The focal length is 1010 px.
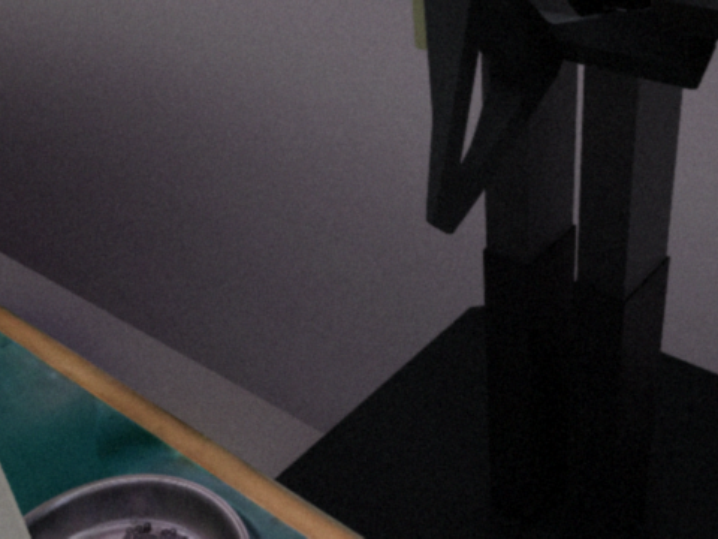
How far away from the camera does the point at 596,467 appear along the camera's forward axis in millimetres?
971

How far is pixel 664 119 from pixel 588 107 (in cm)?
6.6

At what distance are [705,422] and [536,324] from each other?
14.82 inches

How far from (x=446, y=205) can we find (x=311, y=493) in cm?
89.3

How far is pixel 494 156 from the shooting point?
336 mm

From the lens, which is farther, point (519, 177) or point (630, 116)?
point (519, 177)

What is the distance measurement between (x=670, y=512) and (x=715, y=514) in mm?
47

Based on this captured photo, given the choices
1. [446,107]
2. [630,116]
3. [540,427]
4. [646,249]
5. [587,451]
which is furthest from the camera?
[540,427]

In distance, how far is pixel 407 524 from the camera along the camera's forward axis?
1116mm

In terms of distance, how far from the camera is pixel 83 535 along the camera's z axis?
1.631 feet

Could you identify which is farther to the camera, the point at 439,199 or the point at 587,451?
the point at 587,451

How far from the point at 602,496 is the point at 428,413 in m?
0.310

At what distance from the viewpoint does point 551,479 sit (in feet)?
3.614

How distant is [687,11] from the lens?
0.265 meters

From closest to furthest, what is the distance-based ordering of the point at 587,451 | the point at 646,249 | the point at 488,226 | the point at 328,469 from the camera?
1. the point at 646,249
2. the point at 488,226
3. the point at 587,451
4. the point at 328,469

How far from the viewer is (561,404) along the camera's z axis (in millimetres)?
1055

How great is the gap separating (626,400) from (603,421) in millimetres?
29

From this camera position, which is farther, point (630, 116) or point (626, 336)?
point (626, 336)

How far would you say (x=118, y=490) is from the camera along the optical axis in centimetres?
50.0

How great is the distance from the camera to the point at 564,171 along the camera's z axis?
89.0 centimetres

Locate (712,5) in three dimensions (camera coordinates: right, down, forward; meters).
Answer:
(0.091, -0.068, 0.257)

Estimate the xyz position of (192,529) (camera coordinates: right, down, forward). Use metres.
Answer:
(-0.082, 0.127, 0.492)

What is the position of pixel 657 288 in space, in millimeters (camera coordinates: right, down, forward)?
(263, 17, 887)
